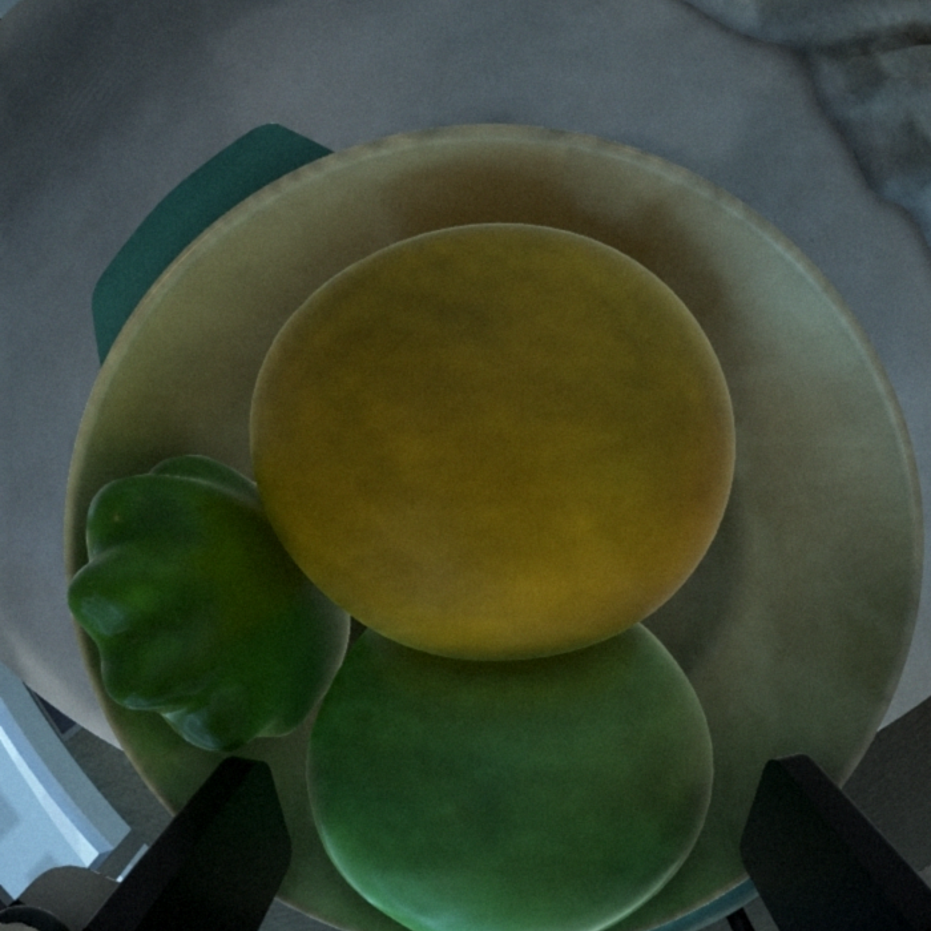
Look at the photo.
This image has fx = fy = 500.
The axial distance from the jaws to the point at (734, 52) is 5.1 cm.
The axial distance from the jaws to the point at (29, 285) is 4.6 cm.
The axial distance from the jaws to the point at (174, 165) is 4.8 cm.
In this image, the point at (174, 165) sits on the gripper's left.
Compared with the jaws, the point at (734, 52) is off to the right.
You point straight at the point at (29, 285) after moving 16.4 cm left and 11.2 cm up.
